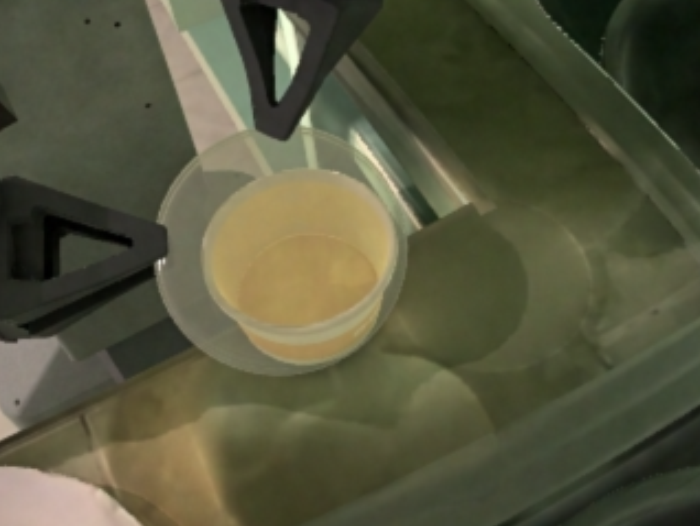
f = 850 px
Q1. Report the depth value at the spot at column 113, row 269.
A1. About 36.7 centimeters.

Q2. Can you see whether the clear tub lid near column 296, row 243 or the spot at column 591, row 496 is farther from the camera?
A2. The spot at column 591, row 496.

Q3. Could you estimate how much farther the spot at column 18, row 412 is from the camera than the spot at column 628, row 144?
A3. About 50.2 centimeters.

Q4. Could you check which is nearer to the camera, the spot at column 472, row 500 or the spot at column 668, row 69?
A4. The spot at column 472, row 500.

